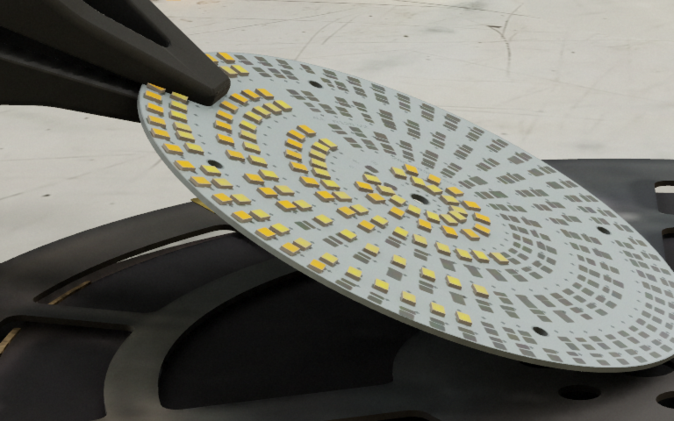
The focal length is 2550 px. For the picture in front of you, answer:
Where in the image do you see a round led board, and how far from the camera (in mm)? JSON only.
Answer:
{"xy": [335, 133], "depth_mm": 560}

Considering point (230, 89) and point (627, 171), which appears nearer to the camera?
point (230, 89)

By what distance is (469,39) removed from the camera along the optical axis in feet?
2.899

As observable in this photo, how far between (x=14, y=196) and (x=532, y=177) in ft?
0.585

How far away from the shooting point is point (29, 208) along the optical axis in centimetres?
69.3

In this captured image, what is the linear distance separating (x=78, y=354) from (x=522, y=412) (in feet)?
0.339

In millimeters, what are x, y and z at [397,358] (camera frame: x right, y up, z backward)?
(13, -31, -536)

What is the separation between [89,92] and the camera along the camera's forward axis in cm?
53.6

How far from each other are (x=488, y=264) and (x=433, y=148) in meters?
0.057

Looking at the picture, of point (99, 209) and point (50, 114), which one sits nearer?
point (99, 209)

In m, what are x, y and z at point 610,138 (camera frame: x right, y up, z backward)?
(0.081, 0.021, -0.753)

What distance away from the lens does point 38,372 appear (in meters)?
0.539

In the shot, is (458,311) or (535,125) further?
(535,125)

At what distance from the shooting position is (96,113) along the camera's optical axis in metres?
0.538

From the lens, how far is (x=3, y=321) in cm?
56.5

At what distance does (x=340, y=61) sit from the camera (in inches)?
33.66

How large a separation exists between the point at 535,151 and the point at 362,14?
20.1cm

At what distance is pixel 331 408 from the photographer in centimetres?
50.8
